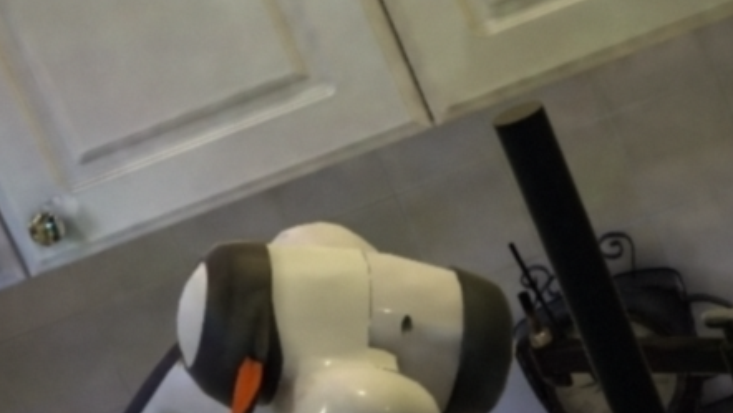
Query: Find the depth of the spot at pixel (286,208). Answer in meters.
Result: 2.45 meters
Query: What is the distance between the camera and the spot at pixel (101,93)? Answer in meters.
Result: 2.10 meters
Query: Give an estimate of the distance between the spot at pixel (286,208) and the spot at pixel (413,171). Answer in meters.
Result: 0.13 meters
